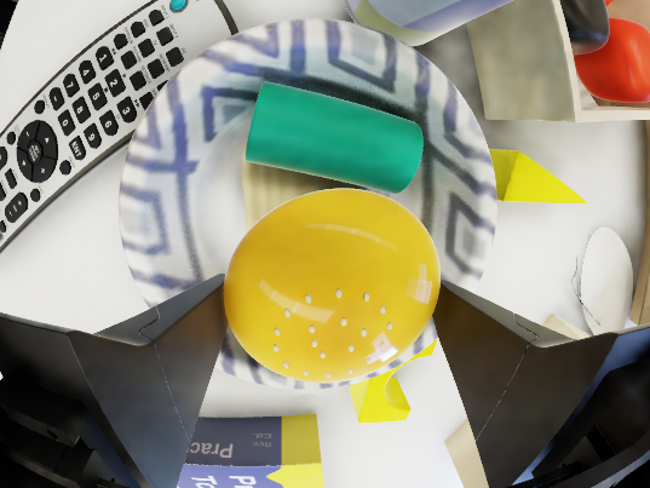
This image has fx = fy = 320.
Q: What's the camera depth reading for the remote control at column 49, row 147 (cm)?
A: 9.9 centimeters.
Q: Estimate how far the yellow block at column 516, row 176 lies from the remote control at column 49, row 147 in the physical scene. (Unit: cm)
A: 20.6 centimeters.
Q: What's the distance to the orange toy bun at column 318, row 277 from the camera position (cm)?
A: 8.3 centimeters.
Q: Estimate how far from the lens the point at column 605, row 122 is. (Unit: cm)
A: 14.5 centimeters.
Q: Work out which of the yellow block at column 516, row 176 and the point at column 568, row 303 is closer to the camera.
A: The yellow block at column 516, row 176.
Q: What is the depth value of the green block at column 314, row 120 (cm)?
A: 9.9 centimeters.
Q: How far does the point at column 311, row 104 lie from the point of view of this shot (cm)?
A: 9.9 centimeters.
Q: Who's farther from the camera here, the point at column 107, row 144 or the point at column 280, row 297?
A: The point at column 107, row 144.
